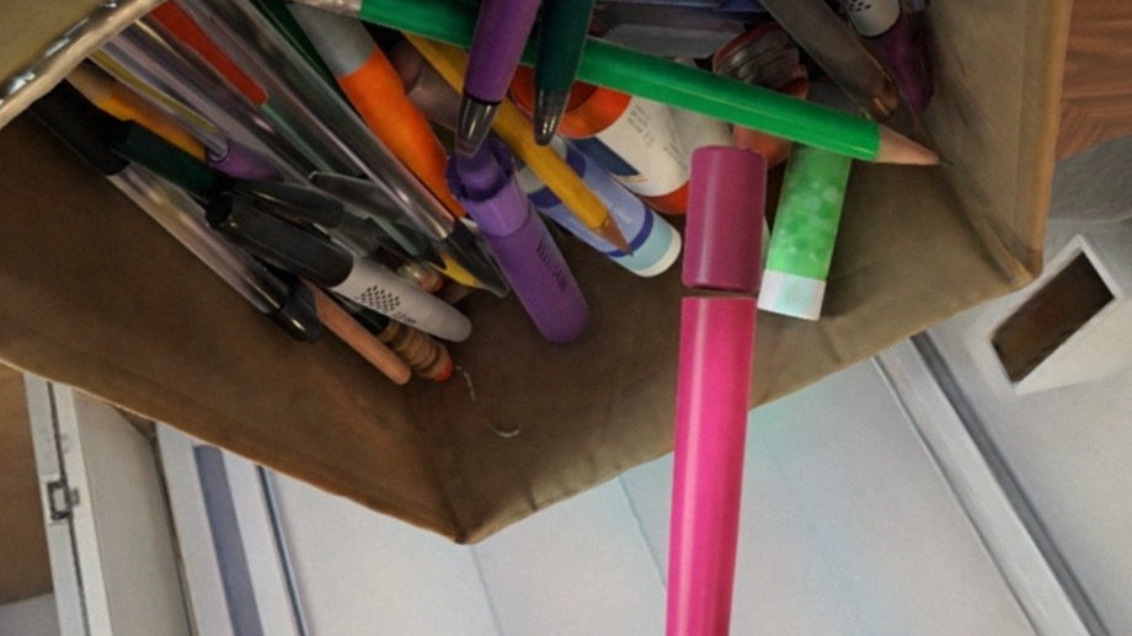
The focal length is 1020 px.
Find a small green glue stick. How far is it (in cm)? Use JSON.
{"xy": [827, 180], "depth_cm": 30.7}
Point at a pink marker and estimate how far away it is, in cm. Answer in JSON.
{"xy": [715, 544], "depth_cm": 14.8}
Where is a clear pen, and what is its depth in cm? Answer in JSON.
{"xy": [367, 147], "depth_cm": 23.7}
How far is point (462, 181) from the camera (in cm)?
25.9
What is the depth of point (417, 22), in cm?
21.2
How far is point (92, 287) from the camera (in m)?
0.221
